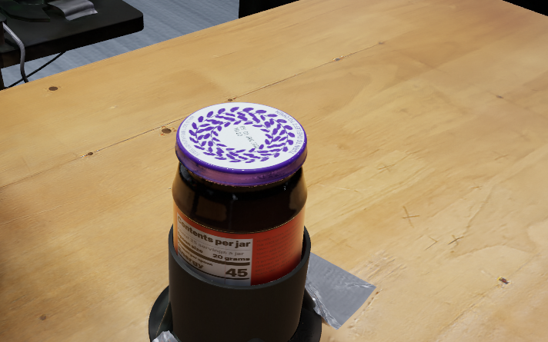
The camera is separated from the spot at column 228, row 138 by 362 millimeters.
Seen from the camera, the spot at column 500, row 136 lies at a depth of 637 millimeters.
The range from the camera to the spot at column 172, row 310 is 410 millimeters.
A straight line from the spot at column 75, row 187 to the spot at column 140, row 270 would be 108 millimeters long.
In this photo, of the spot at column 299, row 16 and the spot at column 285, row 292, the one closer to the camera is the spot at column 285, row 292.
Looking through the camera, the spot at column 75, row 187 is about 543 millimeters away.
The distance of the spot at column 228, row 138 from the spot at column 500, row 136 is about 355 millimeters.
